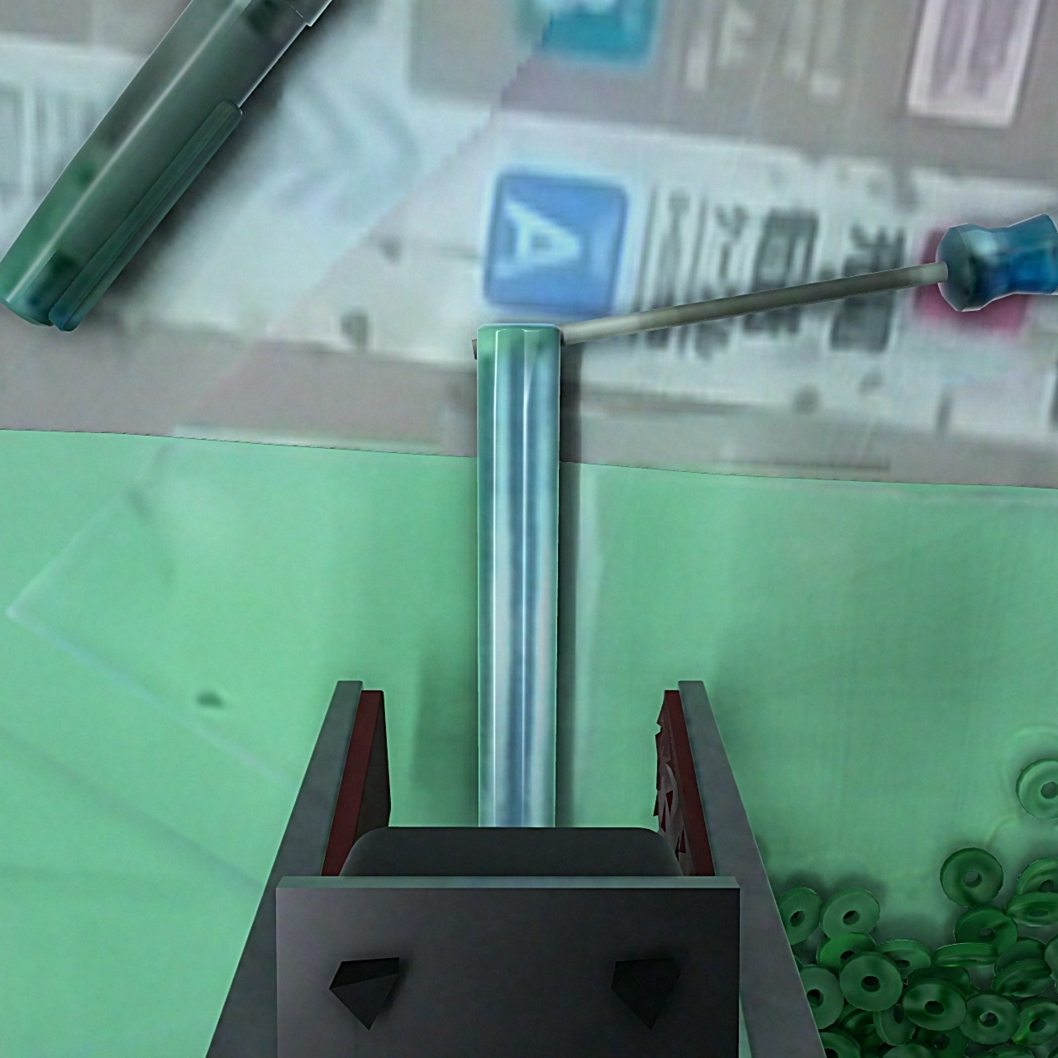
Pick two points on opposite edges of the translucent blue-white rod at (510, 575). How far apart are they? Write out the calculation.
Actual span ≈ 1.2 cm
Endpoints: (477, 575), (557, 575)
Span in the image = 557 − 477 = 80 px
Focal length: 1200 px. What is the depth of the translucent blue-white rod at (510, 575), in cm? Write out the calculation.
Distance = focal length × actual span ÷ span in the image = 1200 × 1.2 ÷ 80 = 18.0 cm
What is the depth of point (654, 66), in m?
0.173
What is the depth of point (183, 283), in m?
0.180
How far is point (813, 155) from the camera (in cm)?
17.5
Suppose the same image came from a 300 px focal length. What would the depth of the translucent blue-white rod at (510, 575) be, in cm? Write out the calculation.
Distance = focal length × actual span ÷ span in the image = 300 × 1.2 ÷ 80 = 4.5 cm
